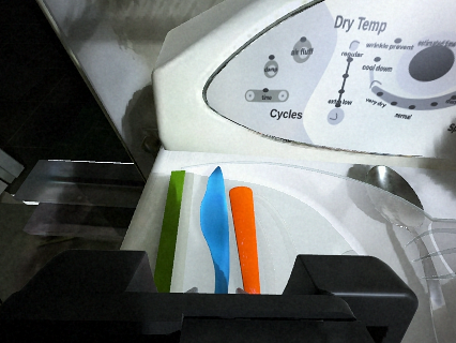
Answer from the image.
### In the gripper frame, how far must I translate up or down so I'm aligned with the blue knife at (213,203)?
up by 2.9 centimeters

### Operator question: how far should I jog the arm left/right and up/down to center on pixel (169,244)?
left by 4.1 centimeters; up by 0.0 centimeters

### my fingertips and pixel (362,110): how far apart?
18.8 centimeters

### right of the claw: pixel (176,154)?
no

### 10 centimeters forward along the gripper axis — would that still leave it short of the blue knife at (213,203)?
no

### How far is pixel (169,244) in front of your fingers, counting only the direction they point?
4.8 centimeters

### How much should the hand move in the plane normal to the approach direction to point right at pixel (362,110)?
right by 12.6 centimeters; up by 10.7 centimeters

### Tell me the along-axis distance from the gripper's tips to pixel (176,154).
13.3 centimeters

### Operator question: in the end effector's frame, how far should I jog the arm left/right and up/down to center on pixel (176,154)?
left by 4.7 centimeters; up by 5.5 centimeters

